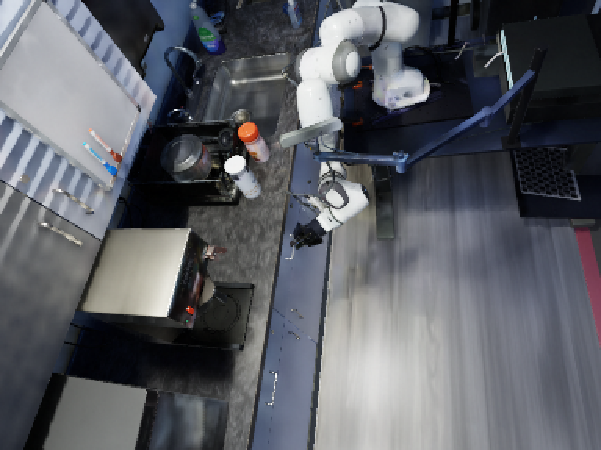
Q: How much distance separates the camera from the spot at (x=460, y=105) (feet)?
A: 5.0 ft
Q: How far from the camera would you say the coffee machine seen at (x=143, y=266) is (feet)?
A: 3.0 ft
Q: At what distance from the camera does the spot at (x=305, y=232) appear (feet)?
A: 4.7 ft
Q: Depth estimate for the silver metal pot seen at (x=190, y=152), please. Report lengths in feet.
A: 4.5 ft
